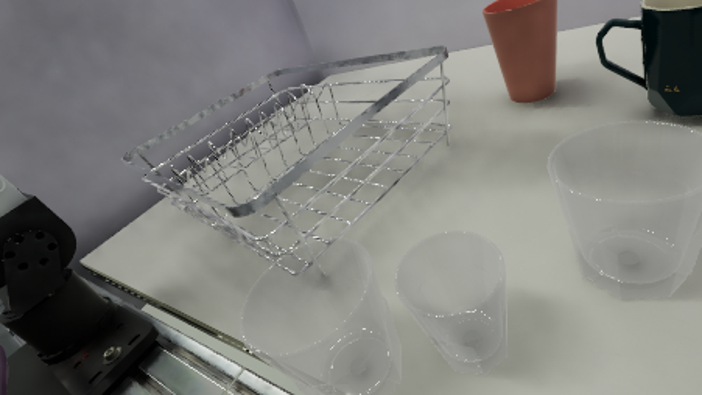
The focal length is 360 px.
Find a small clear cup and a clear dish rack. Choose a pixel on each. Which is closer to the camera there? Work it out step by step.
Small clear cup: at (461, 318), depth ≈ 18.5 cm
Clear dish rack: at (265, 198), depth ≈ 27.4 cm
Depths: 18.5 < 27.4
Closer to the camera: small clear cup
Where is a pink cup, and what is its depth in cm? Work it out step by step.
Pixel: (528, 75)
Opposite edges: (491, 44), (556, 44)
Size in pixels = 556 − 491 = 65 px
Real size ≈ 7.7 cm
Distance = focal length × real size ÷ size in pixels = 360 × 7.7 ÷ 65 = 42.6 cm
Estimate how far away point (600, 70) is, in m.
0.501
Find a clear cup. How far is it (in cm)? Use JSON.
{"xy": [343, 347], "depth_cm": 18.8}
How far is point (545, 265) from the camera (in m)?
0.276
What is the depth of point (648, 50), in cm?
34.4
